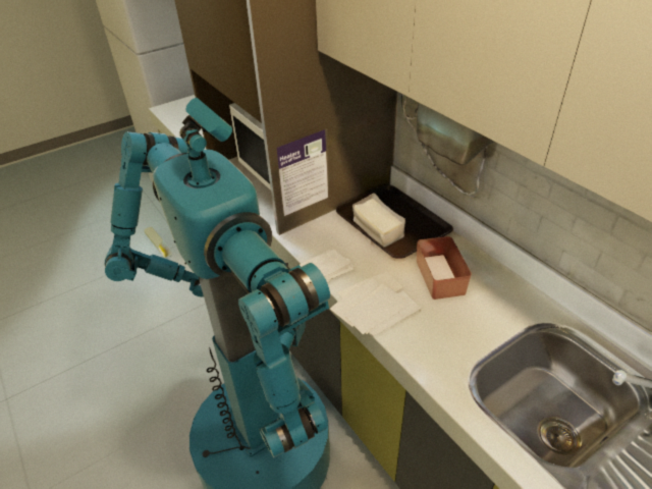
Q: Can you tell how far the reddish-brown box at (453, 286) is from the camera (feet)?
A: Approx. 5.6 ft
Q: Give me the direct distance from the white paper towel at (330, 267) to the reddish-brown box at (453, 286). Report lengths in feet.
A: Approx. 1.4 ft
Q: How much farther from the viewer is the white paper towel at (330, 267) than the spot at pixel (601, 192) (feet)?
A: Approx. 2.8 ft
Q: Give me the range from the camera to the spot at pixel (183, 131). Report lengths in feet.
A: Approx. 4.0 ft
Q: how far is it the spot at pixel (183, 131) to the spot at pixel (220, 392)
Report lengths in feet.
A: Approx. 4.4 ft
Q: Depth reading at the spot at pixel (525, 17) (feet)?
A: Approx. 3.3 ft
Q: Which has the lower depth value, the spot at pixel (367, 349) or the spot at pixel (220, 392)?
A: The spot at pixel (367, 349)
